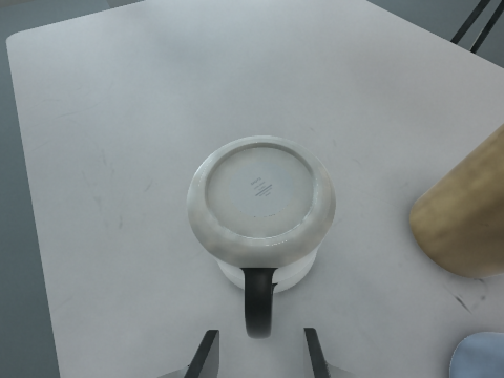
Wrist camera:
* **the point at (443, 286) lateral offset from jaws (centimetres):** 14.4 to the right
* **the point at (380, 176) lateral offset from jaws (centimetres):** 11.8 to the right
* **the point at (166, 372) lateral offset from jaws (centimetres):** 6.8 to the left
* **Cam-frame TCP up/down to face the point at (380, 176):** up
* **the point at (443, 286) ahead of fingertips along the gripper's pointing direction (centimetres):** 6.6
